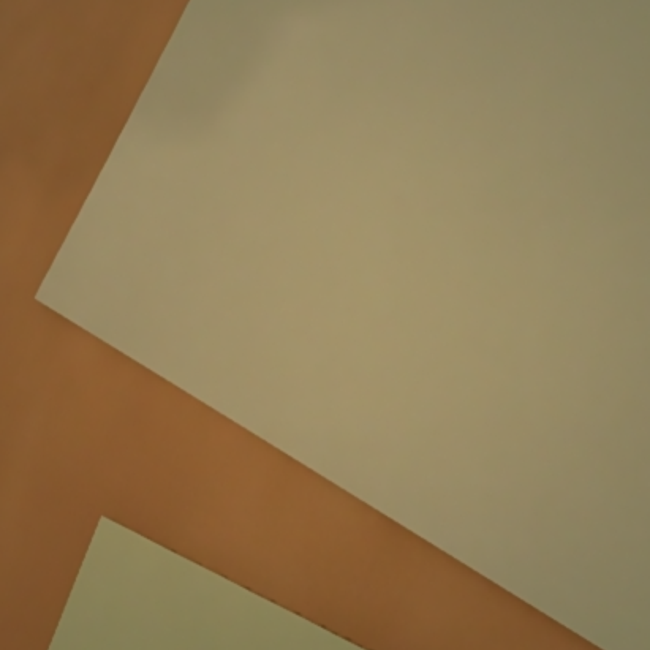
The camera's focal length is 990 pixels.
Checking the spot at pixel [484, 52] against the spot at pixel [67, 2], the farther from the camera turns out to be the spot at pixel [67, 2].
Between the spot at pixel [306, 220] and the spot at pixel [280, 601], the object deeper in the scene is the spot at pixel [306, 220].
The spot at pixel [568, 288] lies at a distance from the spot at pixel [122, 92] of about 6.8 inches.
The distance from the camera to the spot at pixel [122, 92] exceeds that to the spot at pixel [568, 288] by 4.8 inches.
